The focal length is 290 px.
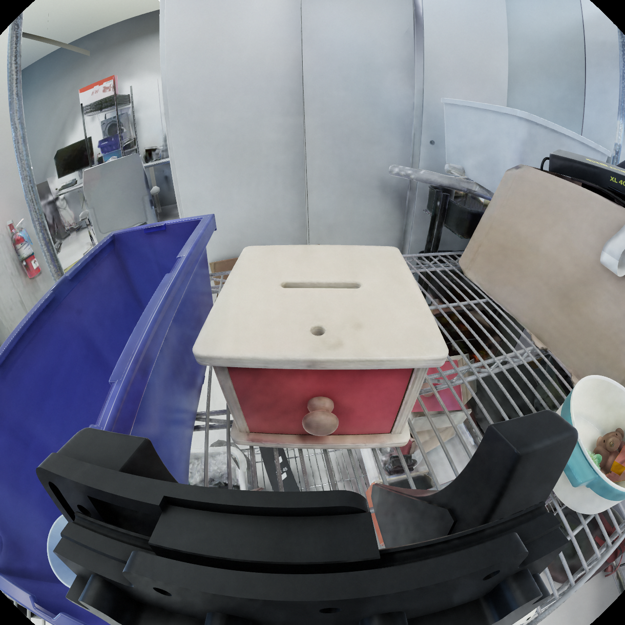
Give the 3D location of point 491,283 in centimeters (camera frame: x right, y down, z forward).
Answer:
(28.2, -4.5, 39.1)

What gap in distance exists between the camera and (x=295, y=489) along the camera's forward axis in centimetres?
58.8

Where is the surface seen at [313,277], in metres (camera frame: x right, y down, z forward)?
(0.001, -0.027, 0.220)

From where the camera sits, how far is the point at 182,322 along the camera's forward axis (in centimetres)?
20.9

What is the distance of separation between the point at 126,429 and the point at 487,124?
900 millimetres

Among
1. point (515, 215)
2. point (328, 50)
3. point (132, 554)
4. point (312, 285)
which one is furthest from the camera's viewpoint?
point (328, 50)

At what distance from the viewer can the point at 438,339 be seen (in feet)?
0.528

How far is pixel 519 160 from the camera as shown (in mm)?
504

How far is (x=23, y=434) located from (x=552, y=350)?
1.811 feet

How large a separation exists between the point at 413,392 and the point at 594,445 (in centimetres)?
24.1

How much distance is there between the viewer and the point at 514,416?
57.5cm

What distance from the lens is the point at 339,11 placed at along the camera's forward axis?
595mm

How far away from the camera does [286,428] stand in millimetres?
214

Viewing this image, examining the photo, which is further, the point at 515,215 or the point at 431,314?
the point at 515,215

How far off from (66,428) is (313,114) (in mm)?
1043

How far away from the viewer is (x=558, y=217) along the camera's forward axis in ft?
0.949

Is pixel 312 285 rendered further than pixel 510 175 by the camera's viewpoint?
No
